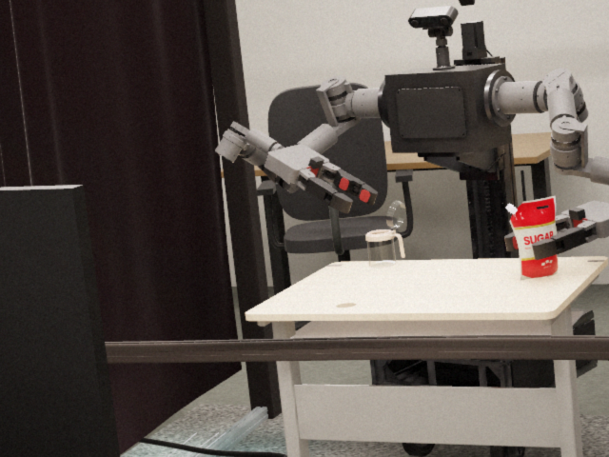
If I'm looking through this camera, how far away is the clear glass jar at 376,242 in feet? Round it. Digits only.
14

I want to know how far the point at 492,205 is from the camera. I need it in feet. Round it. Digits only.
15

what is distance of the point at 498,93 to the camera
I need it in feet. Round it. Digits only.
14

Work out whether the point at 293,364 or the point at 389,97 is the more distant one.
point at 389,97

What's the camera depth reading for the point at 500,134 in feet? Round it. Digits only.
15

Tell me if the point at 264,161 is beyond 30ft from the camera. Answer yes or no.
no

is the camera less than 40ft away from the point at 500,165
Answer yes or no.
yes

Estimate how far the point at 389,97 lies from the clear glass jar at 376,242 in the physical scene. I need it in feet. Round it. Digits only.
2

